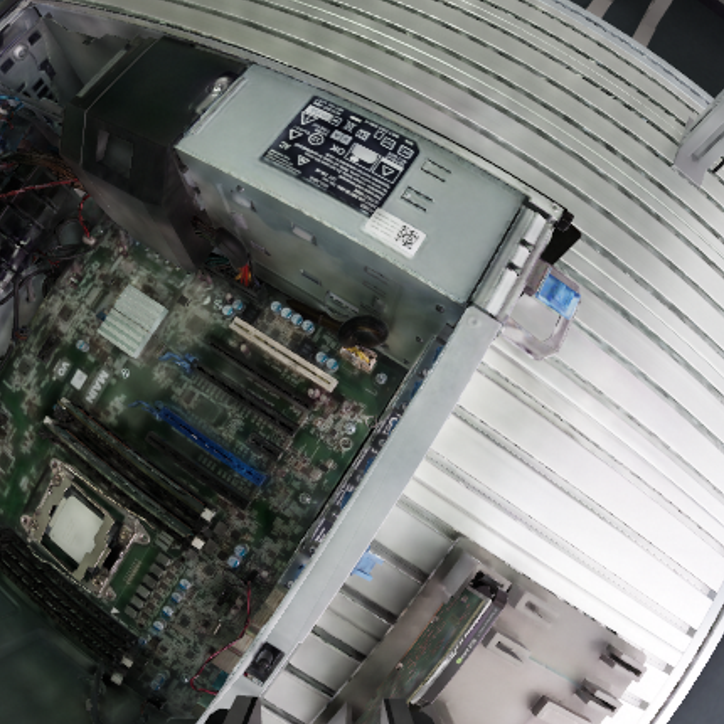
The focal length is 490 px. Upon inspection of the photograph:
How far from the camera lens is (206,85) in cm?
22.8

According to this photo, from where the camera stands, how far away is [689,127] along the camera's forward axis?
427 mm

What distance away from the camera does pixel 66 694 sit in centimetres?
24.2

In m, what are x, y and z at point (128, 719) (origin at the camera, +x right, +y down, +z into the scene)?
(-0.163, 0.253, 0.256)

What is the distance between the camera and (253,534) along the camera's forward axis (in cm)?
32.2

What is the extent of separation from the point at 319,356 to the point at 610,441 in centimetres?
24.7

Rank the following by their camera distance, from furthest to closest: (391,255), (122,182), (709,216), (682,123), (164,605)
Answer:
1. (682,123)
2. (709,216)
3. (164,605)
4. (122,182)
5. (391,255)

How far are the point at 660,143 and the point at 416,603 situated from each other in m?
0.516

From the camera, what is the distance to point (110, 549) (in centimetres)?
30.3

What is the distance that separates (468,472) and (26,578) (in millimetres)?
364

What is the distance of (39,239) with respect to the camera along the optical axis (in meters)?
0.354

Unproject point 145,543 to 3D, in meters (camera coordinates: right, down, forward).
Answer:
(-0.156, 0.130, 0.316)

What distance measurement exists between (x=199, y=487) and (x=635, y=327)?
382 mm

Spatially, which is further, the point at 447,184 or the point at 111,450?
the point at 111,450

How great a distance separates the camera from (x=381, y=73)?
1.427 feet

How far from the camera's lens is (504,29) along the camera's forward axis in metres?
0.460

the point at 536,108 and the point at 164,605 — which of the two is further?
the point at 536,108

